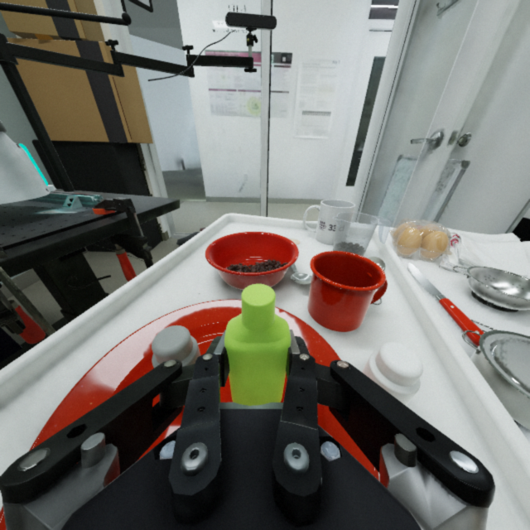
Edge to edge, how wide is the red mug seen at 344,292?
Answer: My estimate is 0.112 meters.
Between the red mug seen at 344,292 and the red bowl seen at 243,243, which is further from where the shot was taken?
Answer: Farther: the red bowl
